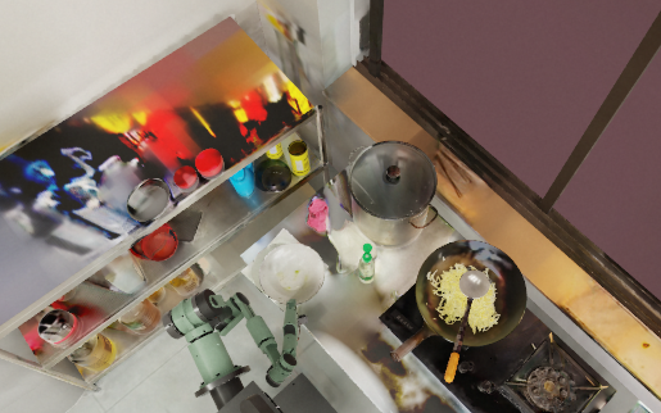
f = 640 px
Question: Relative to the camera, is the white round bowl @ (294, 266) nearer than the dark rounded container @ (272, 178)?
Answer: Yes.

Question: Which is nearest the camera out of the steel stockpot @ (410, 230) and pixel (105, 339)?
Answer: The steel stockpot @ (410, 230).

Question: How far is the round metal dish @ (144, 200) from where the picture was taken? Give it in metres.
Answer: ~2.32 m.

Question: distance camera the glass pot lid @ (374, 182)
Give it in metres.
Answer: ~2.24 m.

Question: Checking: how far is the dark wok @ (480, 253) from my camera right now? Give it in metres.
Answer: ~2.24 m.

Question: What distance is pixel (82, 227) from the camera at? Give it in metres.
Answer: ~2.29 m.

Question: Compute the norm of the vector from the white round bowl @ (294, 266) to the dark rounded container @ (272, 178). Give it in metres.
Answer: ~0.55 m.

Question: Next, the distance between the steel stockpot @ (410, 230) and the round metal dish @ (144, 200). Give it in metres.
Answer: ~0.98 m.

